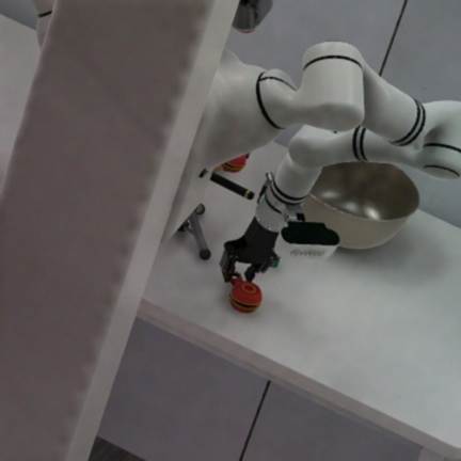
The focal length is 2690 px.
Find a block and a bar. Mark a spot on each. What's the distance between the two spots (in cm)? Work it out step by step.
Block: pixel (239, 297), depth ≈ 411.9 cm
Bar: pixel (243, 191), depth ≈ 418.7 cm
Difference across the image ≈ 16.3 cm
Depth difference = 418.7 - 411.9 = 6.8 cm
Distance = √(difference across the image² + depth difference²) = √(16.3² + 6.8²) = 17.7 cm
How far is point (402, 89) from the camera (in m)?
4.483
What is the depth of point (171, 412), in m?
4.908
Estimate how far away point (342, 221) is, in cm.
430.9
